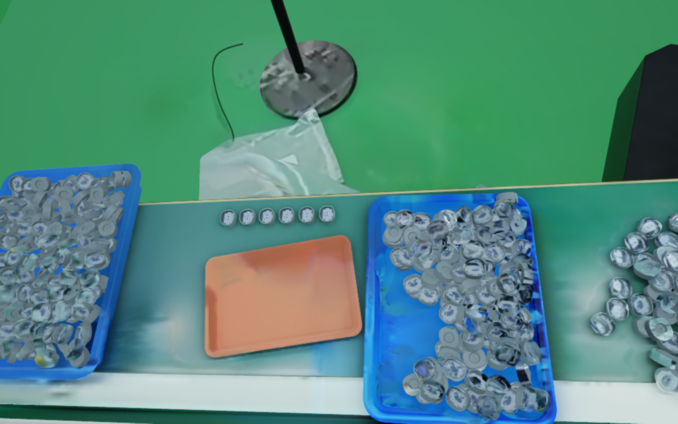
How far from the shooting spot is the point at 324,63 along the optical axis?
1.81 metres

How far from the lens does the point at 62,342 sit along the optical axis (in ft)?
2.25

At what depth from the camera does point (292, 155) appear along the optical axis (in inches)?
66.32

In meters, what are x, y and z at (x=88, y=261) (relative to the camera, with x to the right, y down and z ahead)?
(-0.411, 0.081, 0.734)

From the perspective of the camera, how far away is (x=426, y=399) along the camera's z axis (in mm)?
594

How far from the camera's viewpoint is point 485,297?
62.7 centimetres

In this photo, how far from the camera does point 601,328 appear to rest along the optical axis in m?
0.61

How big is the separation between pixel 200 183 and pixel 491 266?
1.32 metres

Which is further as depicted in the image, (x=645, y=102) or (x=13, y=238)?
(x=645, y=102)

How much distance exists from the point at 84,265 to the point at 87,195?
0.415 feet

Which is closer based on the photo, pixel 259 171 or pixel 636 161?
pixel 636 161

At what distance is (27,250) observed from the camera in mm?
762

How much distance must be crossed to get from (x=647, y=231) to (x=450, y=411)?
391 mm

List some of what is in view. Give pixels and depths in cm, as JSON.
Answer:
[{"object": "grey housing", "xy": [665, 381], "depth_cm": 57.1}, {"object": "orange tray", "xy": [262, 307], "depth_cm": 70.6}, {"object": "grey housings", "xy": [67, 298], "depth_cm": 70.8}]

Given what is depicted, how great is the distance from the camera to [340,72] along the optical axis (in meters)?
1.79

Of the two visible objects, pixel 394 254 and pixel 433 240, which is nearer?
pixel 433 240

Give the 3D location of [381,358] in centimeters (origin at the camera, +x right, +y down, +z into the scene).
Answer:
(6.1, 21.2, 64.5)

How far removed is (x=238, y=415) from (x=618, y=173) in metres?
1.20
